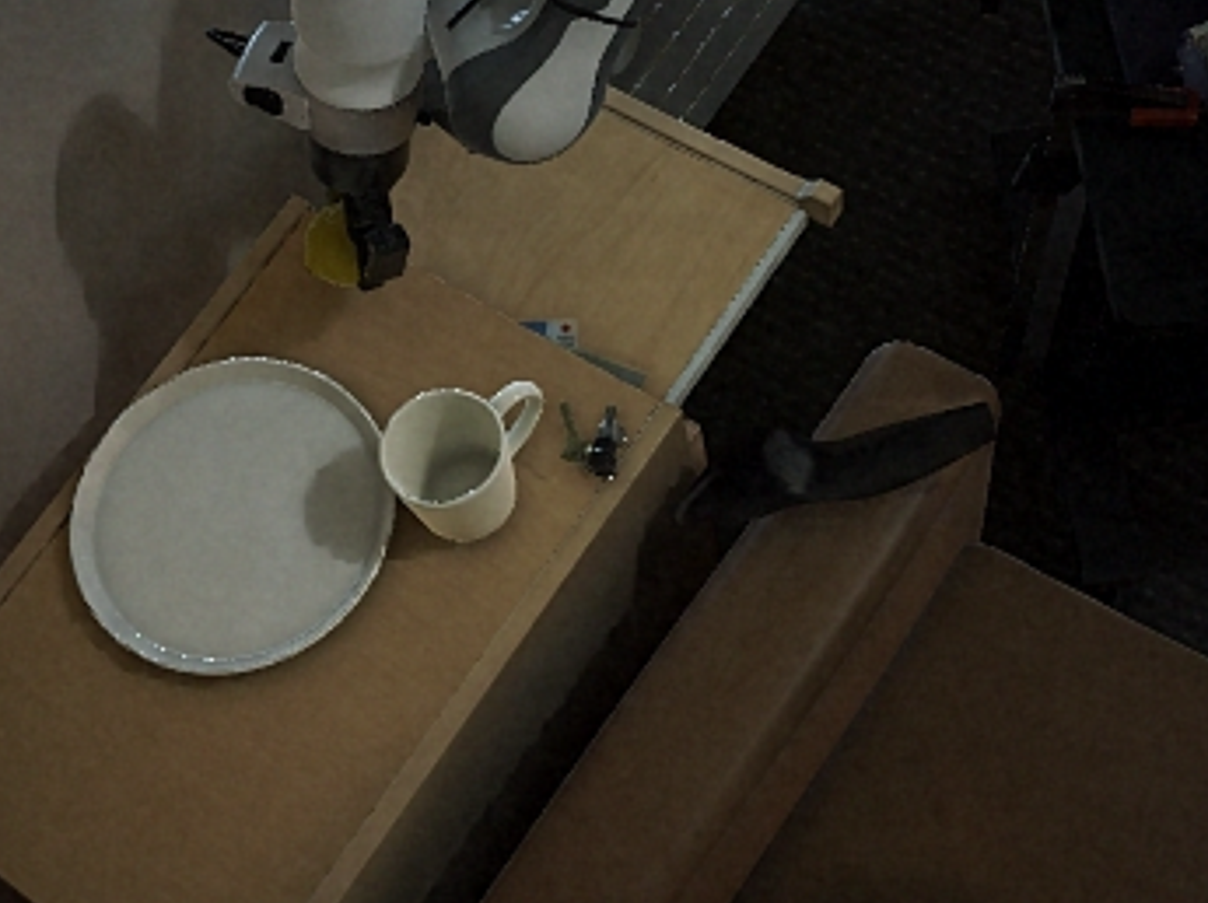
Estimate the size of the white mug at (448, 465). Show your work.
Actual size ~ 10.5 cm
Opposite edges: (430, 528), (470, 392)
Apparent size = sqrt((470 - 430)**2 + (528 - 392)**2) = 142 px
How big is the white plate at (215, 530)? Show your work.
Actual size ~ 26.3 cm
Opposite edges: (112, 636), (353, 395)
Apparent size = sqrt((353 - 112)**2 + (636 - 395)**2) = 341 px
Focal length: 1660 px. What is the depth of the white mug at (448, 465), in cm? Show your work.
Distance = focal length * actual size / apparent size = 1660 * 10.5 / 142 = 122.7 cm
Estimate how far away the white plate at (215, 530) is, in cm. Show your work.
Distance = focal length * actual size / apparent size = 1660 * 26.3 / 341 = 128.0 cm
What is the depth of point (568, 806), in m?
1.22
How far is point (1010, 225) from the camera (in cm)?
201.1
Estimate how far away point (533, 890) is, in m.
1.20
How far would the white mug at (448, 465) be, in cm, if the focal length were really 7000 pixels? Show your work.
Distance = focal length * actual size / apparent size = 7000 * 10.5 / 142 = 517.6 cm
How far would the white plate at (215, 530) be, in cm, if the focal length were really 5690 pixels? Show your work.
Distance = focal length * actual size / apparent size = 5690 * 26.3 / 341 = 438.8 cm
